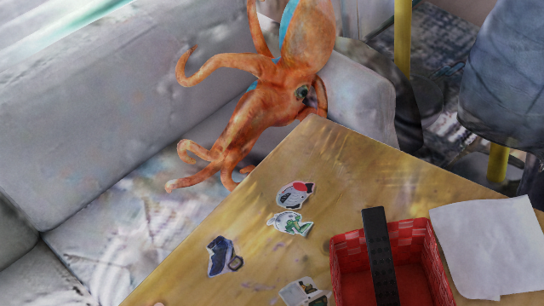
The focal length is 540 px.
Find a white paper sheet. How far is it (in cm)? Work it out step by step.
Pixel: (495, 234)
Edge pixels: (447, 265), (542, 232)
Size in pixels = √((542 - 447)² + (265 - 232)²) = 101 px
Real size ≈ 13.7 cm
Depth = focal length × real size / size in pixels = 540 × 13.7 / 101 = 73.2 cm
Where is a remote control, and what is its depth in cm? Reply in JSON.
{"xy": [380, 277], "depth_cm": 64.0}
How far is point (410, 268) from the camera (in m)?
0.71
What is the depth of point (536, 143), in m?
0.99
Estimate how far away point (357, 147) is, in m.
0.86
